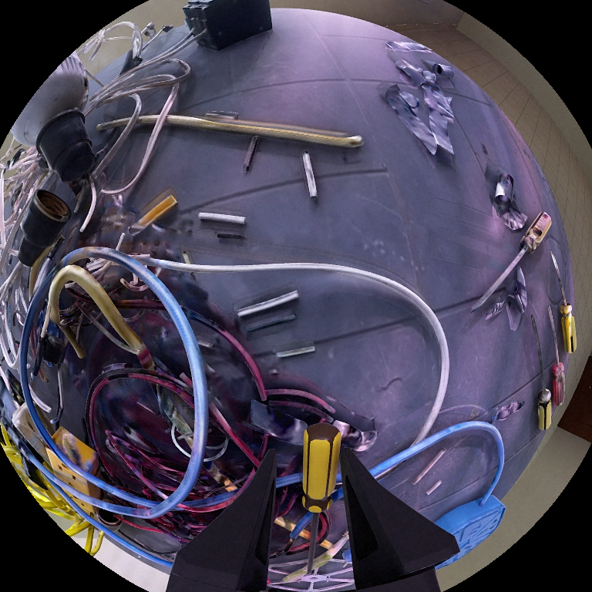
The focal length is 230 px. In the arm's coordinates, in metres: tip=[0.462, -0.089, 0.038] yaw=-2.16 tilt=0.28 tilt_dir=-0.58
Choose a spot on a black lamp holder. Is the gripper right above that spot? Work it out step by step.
Black lamp holder: at (52, 222)
Where the gripper would land: (308, 446)
Error right in the image ≈ -0.179 m
Error up in the image ≈ 0.137 m
Image right, in the arm's axes = (cos(yaw), sin(yaw)) = (cos(-2.16), sin(-2.16)) = (-0.556, -0.831)
Image up, in the arm's axes = (-sin(yaw), cos(yaw)) = (0.831, -0.556)
Move = error right × image right + error up × image up = -0.179 × (-0.556, -0.831) + 0.137 × (0.831, -0.556) = (0.213, 0.073) m
Goal = tip + move = (0.462, -0.089) + (0.213, 0.073) = (0.675, -0.016) m
Distance to move = √(0.213² + 0.073²) = 0.225 m
Lined up (within 0.02 m)? 0.225 ≥ 0.02, so no
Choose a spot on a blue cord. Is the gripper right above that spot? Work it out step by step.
Blue cord: at (198, 363)
Where the gripper would land: (308, 446)
Error right in the image ≈ -0.051 m
Error up in the image ≈ 0.054 m
Image right, in the arm's axes = (cos(yaw), sin(yaw)) = (cos(-2.16), sin(-2.16)) = (-0.556, -0.831)
Image up, in the arm's axes = (-sin(yaw), cos(yaw)) = (0.831, -0.556)
Move = error right × image right + error up × image up = -0.051 × (-0.556, -0.831) + 0.054 × (0.831, -0.556) = (0.073, 0.012) m
Goal = tip + move = (0.462, -0.089) + (0.073, 0.012) = (0.535, -0.077) m
Distance to move = √(0.073² + 0.012²) = 0.074 m
Lined up (within 0.02 m)? 0.074 ≥ 0.02, so no
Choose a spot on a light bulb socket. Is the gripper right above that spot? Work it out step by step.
Light bulb socket: at (76, 164)
Where the gripper would land: (308, 446)
Error right in the image ≈ -0.161 m
Error up in the image ≈ 0.178 m
Image right, in the arm's axes = (cos(yaw), sin(yaw)) = (cos(-2.16), sin(-2.16)) = (-0.556, -0.831)
Image up, in the arm's axes = (-sin(yaw), cos(yaw)) = (0.831, -0.556)
Move = error right × image right + error up × image up = -0.161 × (-0.556, -0.831) + 0.178 × (0.831, -0.556) = (0.237, 0.035) m
Goal = tip + move = (0.462, -0.089) + (0.237, 0.035) = (0.699, -0.054) m
Distance to move = √(0.237² + 0.035²) = 0.240 m
Lined up (within 0.02 m)? 0.240 ≥ 0.02, so no
